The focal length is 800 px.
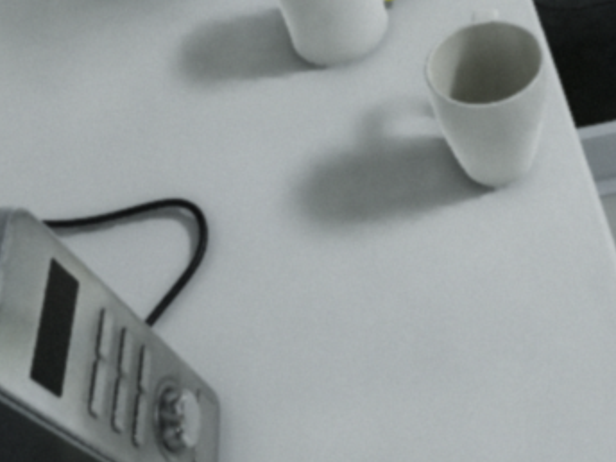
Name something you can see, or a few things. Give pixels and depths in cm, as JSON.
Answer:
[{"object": "plain white mug", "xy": [464, 85], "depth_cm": 54.3}]

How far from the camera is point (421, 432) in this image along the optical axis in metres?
0.488

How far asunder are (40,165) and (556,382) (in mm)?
461

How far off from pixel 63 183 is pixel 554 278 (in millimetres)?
405

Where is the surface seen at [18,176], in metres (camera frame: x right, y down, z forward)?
(-0.259, -0.049, 0.695)

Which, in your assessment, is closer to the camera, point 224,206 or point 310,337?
point 310,337

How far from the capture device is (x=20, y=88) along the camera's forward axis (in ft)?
2.486

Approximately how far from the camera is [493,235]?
1.777ft

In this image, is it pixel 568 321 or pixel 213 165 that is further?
pixel 213 165

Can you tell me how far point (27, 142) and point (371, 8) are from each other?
1.098ft

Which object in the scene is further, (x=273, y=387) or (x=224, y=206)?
(x=224, y=206)

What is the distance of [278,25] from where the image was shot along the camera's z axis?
0.703m

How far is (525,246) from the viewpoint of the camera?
53.2 centimetres

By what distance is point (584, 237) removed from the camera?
1.720 feet

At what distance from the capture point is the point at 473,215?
55.3 centimetres

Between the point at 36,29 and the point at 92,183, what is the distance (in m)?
0.238

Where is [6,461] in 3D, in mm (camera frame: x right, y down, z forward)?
(-110, 84, 288)

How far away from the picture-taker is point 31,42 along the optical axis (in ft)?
2.598
